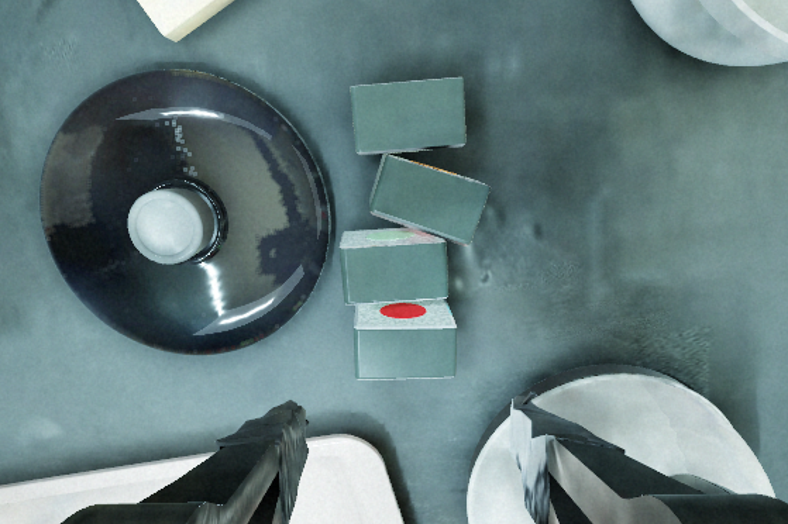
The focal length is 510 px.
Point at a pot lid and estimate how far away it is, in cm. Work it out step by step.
Pixel: (171, 233)
Edge pixels: (77, 105), (291, 318)
Span in the image = sqrt((291 - 77)**2 + (318 - 105)**2) = 302 px
Actual span ~ 11.1 cm
Distance = focal length * actual span / span in the image = 510 * 11.1 / 302 = 18.7 cm
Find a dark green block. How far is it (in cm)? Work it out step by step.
Pixel: (368, 259)
Edge pixels: (341, 268), (446, 262)
Span in the image = sqrt((446 - 341)**2 + (268 - 262)**2) = 105 px
Actual span ~ 3.7 cm
Distance = focal length * actual span / span in the image = 510 * 3.7 / 105 = 18.0 cm
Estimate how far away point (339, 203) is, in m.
0.208
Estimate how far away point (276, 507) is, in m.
0.120
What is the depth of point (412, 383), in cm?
22.9
